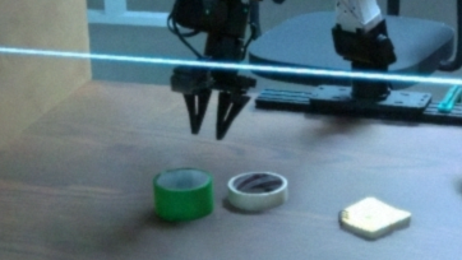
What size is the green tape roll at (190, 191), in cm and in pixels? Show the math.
True size ≈ 8.7 cm
Edge pixels: (154, 196), (212, 192)
Apparent size = √((212 - 154)² + (196 - 192)²) = 58 px
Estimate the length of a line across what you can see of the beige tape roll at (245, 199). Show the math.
True size ≈ 8.7 cm
Edge pixels: (228, 191), (287, 191)
Apparent size = 287 - 228 = 59 px
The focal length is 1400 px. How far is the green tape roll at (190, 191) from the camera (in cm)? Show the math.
Depth = focal length × true size / apparent size = 1400 × 8.7 / 58 = 210.0 cm
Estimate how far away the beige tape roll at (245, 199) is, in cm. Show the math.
Depth = focal length × true size / apparent size = 1400 × 8.7 / 59 = 206.4 cm
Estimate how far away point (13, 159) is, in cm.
236.2
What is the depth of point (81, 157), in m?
2.346
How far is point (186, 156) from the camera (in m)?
2.310
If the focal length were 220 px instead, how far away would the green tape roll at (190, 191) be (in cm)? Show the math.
Depth = focal length × true size / apparent size = 220 × 8.7 / 58 = 33.0 cm
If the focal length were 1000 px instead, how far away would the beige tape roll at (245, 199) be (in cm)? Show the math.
Depth = focal length × true size / apparent size = 1000 × 8.7 / 59 = 147.5 cm
